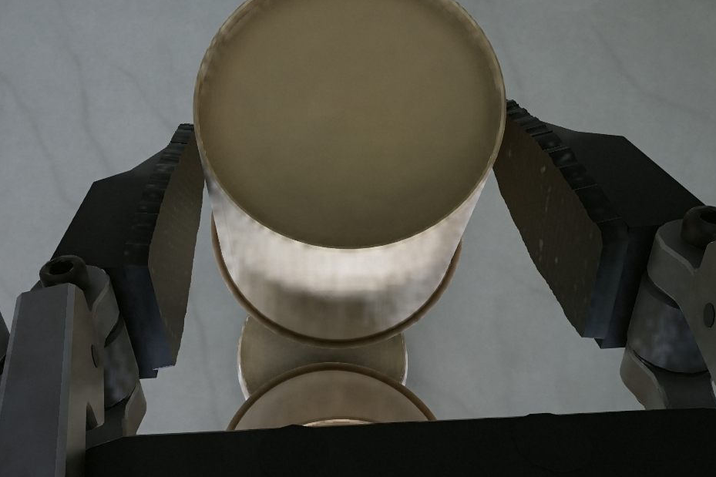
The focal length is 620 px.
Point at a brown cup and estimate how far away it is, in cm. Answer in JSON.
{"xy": [378, 75], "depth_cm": 10.6}
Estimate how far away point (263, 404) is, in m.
0.165
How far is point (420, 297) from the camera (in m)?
0.153
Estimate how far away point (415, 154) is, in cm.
10.2
